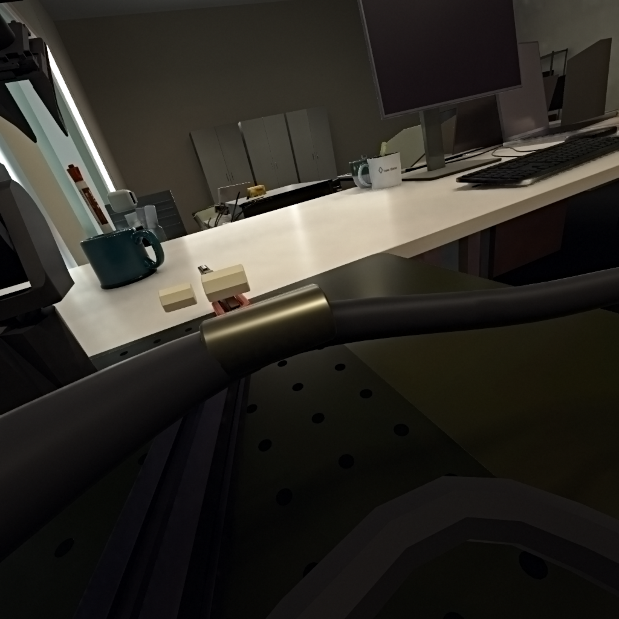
Depth estimate for the dark teal mug at (112,268), please.
Answer:
54.2 centimeters
How far does the black keyboard at (560,159) lie from the point of view of this shot?
Answer:
64.4 centimeters
For my depth test, please say which of the white mug at (382,176) and the surface at (410,480) is the farther object.
Answer:
The white mug at (382,176)
What's the length of the vector from the white mug at (382,176) to the monitor at (437,57)?
Answer:
33.2 centimeters
Depth reading at the monitor at (437,57)?
Answer:
84.1 centimeters
Find the distance between the surface at (62,320) and the camera.
Answer:
16.3 centimeters
How far is the surface at (45,435) from where the picture was taken?
Answer:
2.2 centimeters
For this image, is the camera closer to the surface at (193,341) or not, when compared with the surface at (435,158)? Write 1 for yes and 0 for no.
Answer:
1
